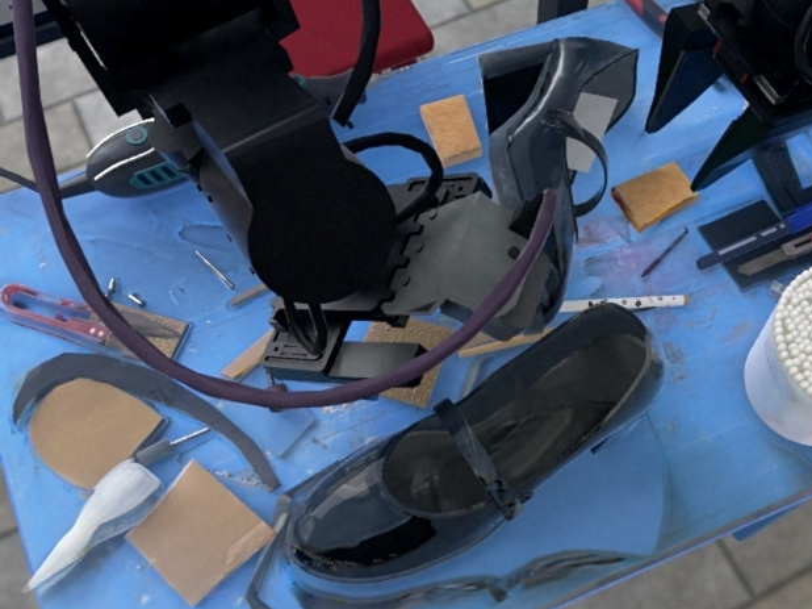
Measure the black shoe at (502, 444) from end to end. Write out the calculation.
Real size ≈ 24.0 cm
Endpoints: (302, 569), (662, 346)
Size in the image = √((662 - 302)² + (569 - 346)²) = 423 px
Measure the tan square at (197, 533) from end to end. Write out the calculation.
Real size ≈ 6.7 cm
Endpoints: (161, 497), (234, 570)
Size in the image = √((234 - 161)² + (570 - 497)²) = 103 px
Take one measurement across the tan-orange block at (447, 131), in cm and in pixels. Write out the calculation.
Real size ≈ 3.4 cm
Endpoints: (431, 137), (472, 123)
Size in the image = √((472 - 431)² + (137 - 123)²) = 43 px
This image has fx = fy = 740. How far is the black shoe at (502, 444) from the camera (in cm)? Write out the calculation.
Distance from the camera = focal length · real size / size in the image = 740 · 24.0 / 423 = 42.0 cm
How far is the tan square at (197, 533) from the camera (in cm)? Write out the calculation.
Distance from the camera = focal length · real size / size in the image = 740 · 6.7 / 103 = 48.1 cm
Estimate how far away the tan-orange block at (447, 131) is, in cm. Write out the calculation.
Distance from the camera = focal length · real size / size in the image = 740 · 3.4 / 43 = 58.5 cm
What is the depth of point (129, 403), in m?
0.487
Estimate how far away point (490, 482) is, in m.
0.408
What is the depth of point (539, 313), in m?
0.445
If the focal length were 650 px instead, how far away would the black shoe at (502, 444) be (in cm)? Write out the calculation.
Distance from the camera = focal length · real size / size in the image = 650 · 24.0 / 423 = 36.9 cm
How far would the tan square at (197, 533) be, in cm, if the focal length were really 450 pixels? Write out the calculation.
Distance from the camera = focal length · real size / size in the image = 450 · 6.7 / 103 = 29.3 cm
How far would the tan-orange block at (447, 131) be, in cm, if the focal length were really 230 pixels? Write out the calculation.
Distance from the camera = focal length · real size / size in the image = 230 · 3.4 / 43 = 18.2 cm
